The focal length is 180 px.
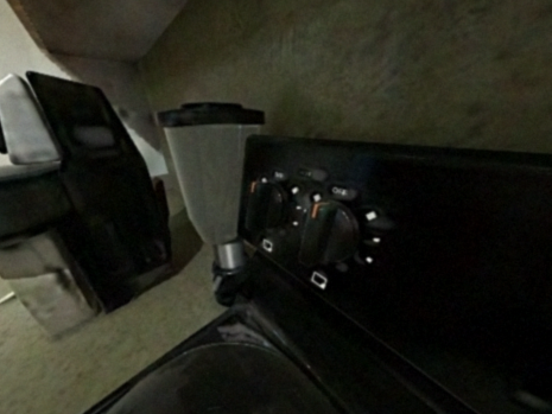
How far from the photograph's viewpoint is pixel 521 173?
0.303 feet

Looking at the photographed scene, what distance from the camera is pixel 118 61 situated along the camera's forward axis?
76.7cm

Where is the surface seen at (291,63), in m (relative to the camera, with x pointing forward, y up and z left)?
(0.276, 0.206, -0.021)

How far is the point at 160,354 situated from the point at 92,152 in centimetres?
34.8

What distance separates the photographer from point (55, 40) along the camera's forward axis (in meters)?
0.557

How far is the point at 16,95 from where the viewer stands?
0.226 metres

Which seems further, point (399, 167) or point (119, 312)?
point (119, 312)

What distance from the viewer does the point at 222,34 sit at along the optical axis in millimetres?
363

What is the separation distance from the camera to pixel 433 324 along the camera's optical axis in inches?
4.67

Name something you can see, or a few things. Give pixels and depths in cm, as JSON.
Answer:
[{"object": "coffee maker", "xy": [39, 224], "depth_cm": 23.4}, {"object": "blender jar cover", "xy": [190, 119], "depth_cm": 20.0}, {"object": "stove knob", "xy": [337, 235], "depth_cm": 14.2}]

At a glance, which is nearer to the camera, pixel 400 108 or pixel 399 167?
pixel 399 167

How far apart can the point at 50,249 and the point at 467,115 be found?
0.561 m

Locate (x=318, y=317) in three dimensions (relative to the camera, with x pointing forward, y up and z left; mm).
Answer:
(227, -142, -53)

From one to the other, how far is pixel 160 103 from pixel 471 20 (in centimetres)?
91.3

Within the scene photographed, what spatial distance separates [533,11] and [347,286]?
0.231 meters

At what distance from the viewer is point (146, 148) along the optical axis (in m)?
0.929

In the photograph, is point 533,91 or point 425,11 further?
point 425,11

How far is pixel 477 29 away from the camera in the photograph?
155 millimetres
